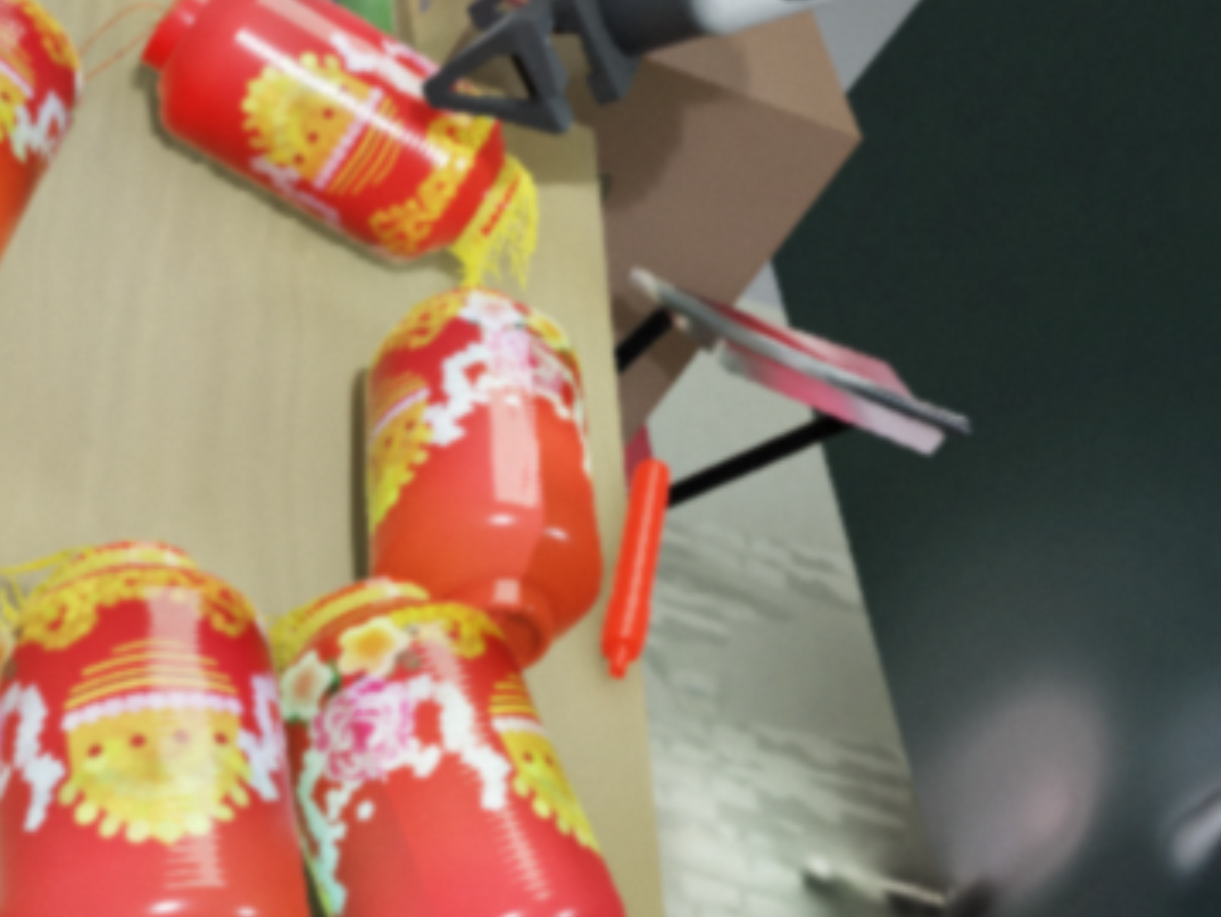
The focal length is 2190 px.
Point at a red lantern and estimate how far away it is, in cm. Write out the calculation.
Pixel: (257, 103)
Opposite edges: (307, 212), (405, 48)
Size in pixels = sqrt((405 - 307)^2 + (212 - 48)^2) = 191 px
Real size: about 10.4 cm
Depth = focal length * real size / size in pixels = 2190 * 10.4 / 191 = 119.2 cm
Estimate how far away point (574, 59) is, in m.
1.452
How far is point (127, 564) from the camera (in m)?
0.877
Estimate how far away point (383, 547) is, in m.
1.006
